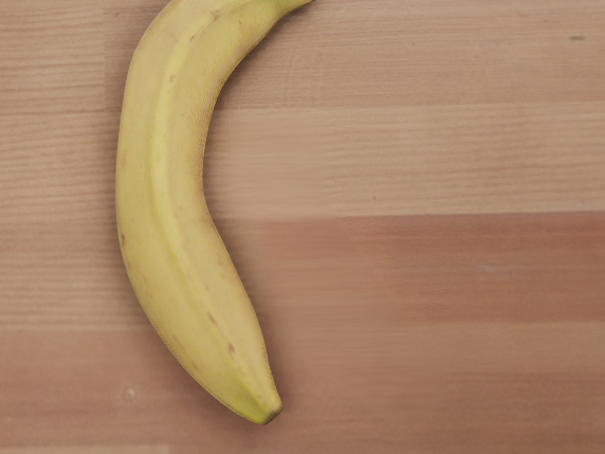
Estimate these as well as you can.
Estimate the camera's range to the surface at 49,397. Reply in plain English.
Measured from the camera, the surface at 49,397 is 36 cm away.
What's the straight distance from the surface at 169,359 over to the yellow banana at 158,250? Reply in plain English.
Measured point to point, the surface at 169,359 and the yellow banana at 158,250 are 6 cm apart.
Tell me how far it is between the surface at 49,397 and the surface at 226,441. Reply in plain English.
The 3D distance between the surface at 49,397 and the surface at 226,441 comes to 7 cm.
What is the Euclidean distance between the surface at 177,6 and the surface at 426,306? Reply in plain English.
The distance from the surface at 177,6 to the surface at 426,306 is 15 cm.
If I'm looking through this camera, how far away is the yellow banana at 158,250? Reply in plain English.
The yellow banana at 158,250 is at a depth of 32 cm.
